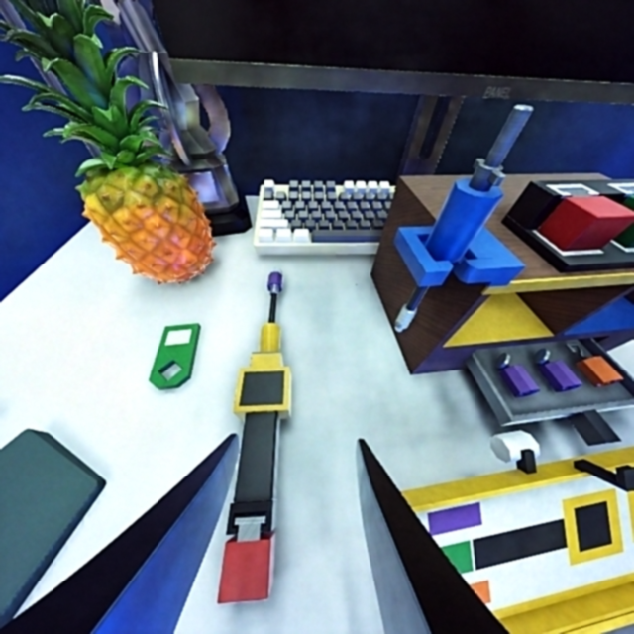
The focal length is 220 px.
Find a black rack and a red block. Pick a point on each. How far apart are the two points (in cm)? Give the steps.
Black rack: pixel (543, 191), depth ≈ 13.5 cm
Red block: pixel (245, 567), depth ≈ 12.1 cm
Difference across the image ≈ 27.4 cm
Depth difference = 13.5 - 12.1 = 1.4 cm
Distance = √(difference across the image² + depth difference²) = √(27.4² + 1.4²) = 27.4 cm
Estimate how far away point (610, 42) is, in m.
0.200
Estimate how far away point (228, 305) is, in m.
0.265
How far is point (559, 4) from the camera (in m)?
0.182
